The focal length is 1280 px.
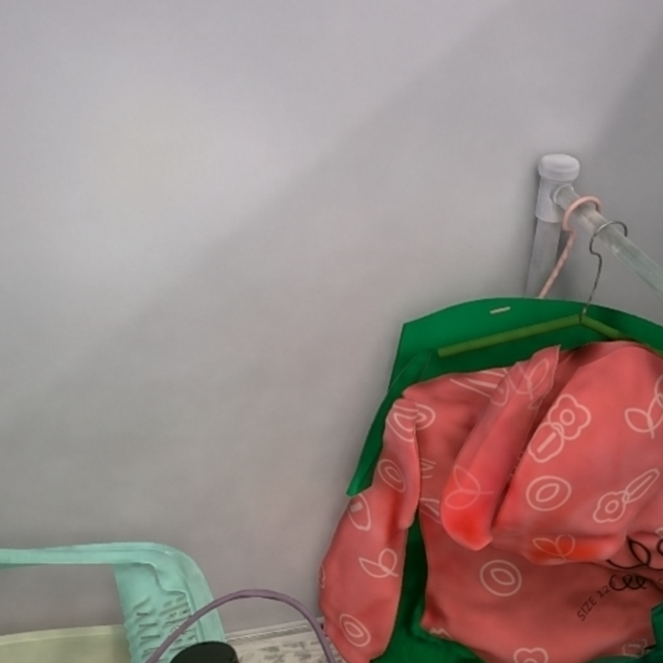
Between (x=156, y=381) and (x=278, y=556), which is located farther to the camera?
(x=278, y=556)

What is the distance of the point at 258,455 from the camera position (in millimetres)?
1357

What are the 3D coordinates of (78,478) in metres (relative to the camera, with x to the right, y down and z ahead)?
(-0.261, 0.152, 1.323)

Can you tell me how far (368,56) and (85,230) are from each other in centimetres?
29.9

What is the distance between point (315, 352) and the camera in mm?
1296

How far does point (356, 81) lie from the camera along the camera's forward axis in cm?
113.5

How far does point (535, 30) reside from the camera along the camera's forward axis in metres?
1.144

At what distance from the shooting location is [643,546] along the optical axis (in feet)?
4.282

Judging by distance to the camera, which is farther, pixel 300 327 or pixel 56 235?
pixel 300 327

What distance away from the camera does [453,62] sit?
1.145 meters

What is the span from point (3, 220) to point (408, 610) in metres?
0.644

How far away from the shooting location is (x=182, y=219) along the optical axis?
1177 millimetres

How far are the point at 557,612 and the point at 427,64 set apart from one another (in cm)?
61.1

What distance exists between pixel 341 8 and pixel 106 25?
199 mm

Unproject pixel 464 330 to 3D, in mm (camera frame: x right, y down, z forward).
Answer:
(131, -1, 1261)

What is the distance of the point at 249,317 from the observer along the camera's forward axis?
1.255 m

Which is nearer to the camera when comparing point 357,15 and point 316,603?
point 357,15

